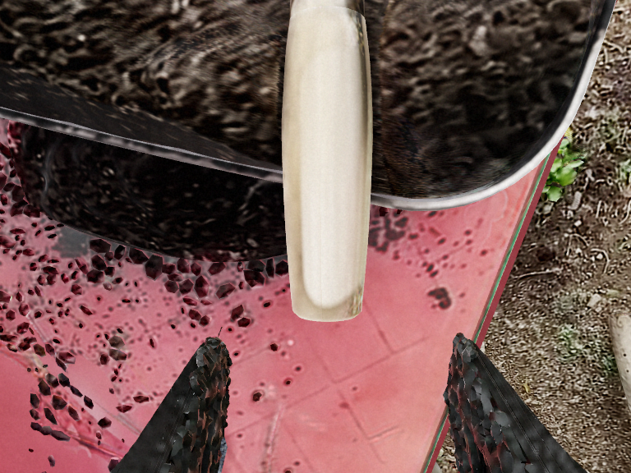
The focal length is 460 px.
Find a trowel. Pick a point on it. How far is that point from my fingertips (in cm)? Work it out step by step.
Where the fingertips would meet: pixel (336, 351), depth ≈ 11.2 cm
Trowel: pixel (320, 140), depth ≈ 15.3 cm
Ahead = object depth - fingertip depth = 15.3 - 11.2 = 4.1 cm
Right of the fingertips ≈ -0.4 cm
Down from the fingertips ≈ -6.0 cm
Distance = √(ahead² + right² + down²) = √(4.1² + (-0.4)² + (-6.0)²) = 7.3 cm
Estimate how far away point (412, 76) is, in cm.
16.7
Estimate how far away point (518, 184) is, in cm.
27.4
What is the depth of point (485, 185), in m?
0.197
